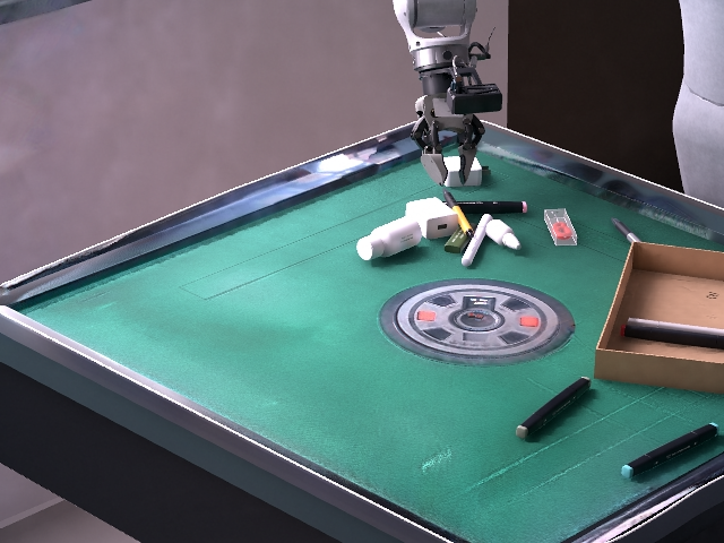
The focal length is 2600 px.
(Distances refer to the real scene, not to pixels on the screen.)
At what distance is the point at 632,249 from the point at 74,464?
0.768 meters

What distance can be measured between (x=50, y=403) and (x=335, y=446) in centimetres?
40.9

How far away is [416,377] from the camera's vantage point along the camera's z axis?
3071 millimetres

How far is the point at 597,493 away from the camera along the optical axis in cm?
283.3

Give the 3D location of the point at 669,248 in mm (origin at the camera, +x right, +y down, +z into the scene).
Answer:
(393, -30, 3327)

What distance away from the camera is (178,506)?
300.8cm

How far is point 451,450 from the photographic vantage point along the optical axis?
2.912 m

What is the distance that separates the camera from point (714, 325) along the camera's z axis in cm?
321.0

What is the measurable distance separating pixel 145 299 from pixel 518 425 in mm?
545

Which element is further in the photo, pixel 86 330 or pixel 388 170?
pixel 388 170

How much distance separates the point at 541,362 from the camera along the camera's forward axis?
122.57 inches

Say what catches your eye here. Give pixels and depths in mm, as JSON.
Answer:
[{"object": "olive-green stick", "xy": [458, 236], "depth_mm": 3409}, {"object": "black marker", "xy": [655, 457], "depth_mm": 2881}, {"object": "white dropper bottle", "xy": [492, 230], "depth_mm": 3413}, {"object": "clear box", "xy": [568, 234], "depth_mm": 3420}, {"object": "white pill bottle", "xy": [388, 233], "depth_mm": 3354}]

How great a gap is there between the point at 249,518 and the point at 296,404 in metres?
0.158

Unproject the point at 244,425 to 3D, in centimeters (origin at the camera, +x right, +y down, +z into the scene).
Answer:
(-13.3, 17.5, 295.3)

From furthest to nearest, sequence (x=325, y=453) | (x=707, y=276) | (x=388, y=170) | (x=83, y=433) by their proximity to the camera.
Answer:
1. (x=388, y=170)
2. (x=707, y=276)
3. (x=83, y=433)
4. (x=325, y=453)

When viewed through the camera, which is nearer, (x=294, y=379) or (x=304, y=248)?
(x=294, y=379)

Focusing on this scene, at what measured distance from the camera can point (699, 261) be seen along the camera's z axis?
332.3 centimetres

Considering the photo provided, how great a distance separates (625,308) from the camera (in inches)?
127.86
